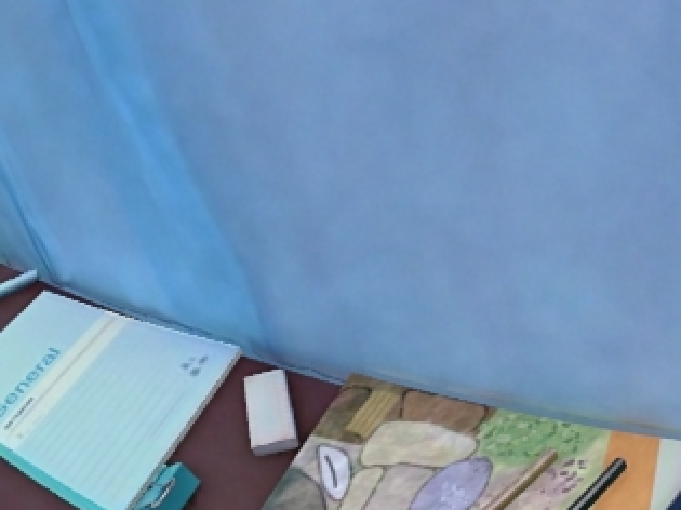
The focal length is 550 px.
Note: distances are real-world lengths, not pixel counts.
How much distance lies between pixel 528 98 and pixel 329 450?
188 millimetres

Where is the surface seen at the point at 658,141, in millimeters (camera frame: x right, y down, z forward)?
(109, -35, 165)

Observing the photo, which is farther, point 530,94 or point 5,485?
point 5,485

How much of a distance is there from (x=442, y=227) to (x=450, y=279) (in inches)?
1.10

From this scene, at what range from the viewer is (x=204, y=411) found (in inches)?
12.57

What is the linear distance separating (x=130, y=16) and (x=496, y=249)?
18.3cm

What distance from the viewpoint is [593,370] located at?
24.0 centimetres

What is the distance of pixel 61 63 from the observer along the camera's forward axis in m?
0.283

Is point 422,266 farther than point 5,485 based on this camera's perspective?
No

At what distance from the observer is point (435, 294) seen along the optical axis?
10.03 inches

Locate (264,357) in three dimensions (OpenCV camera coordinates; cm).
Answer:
(-4.9, 6.8, 35.8)

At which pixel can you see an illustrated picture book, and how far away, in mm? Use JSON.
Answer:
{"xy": [426, 457], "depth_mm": 256}

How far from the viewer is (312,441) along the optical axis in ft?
0.896

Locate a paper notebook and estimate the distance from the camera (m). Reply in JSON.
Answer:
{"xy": [65, 359], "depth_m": 0.362}

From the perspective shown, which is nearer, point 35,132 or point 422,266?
point 422,266

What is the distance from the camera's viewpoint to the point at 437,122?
0.201 meters

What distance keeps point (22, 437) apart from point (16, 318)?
0.135 m

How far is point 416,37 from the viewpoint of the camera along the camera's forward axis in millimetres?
184

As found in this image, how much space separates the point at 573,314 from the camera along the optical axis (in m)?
0.226
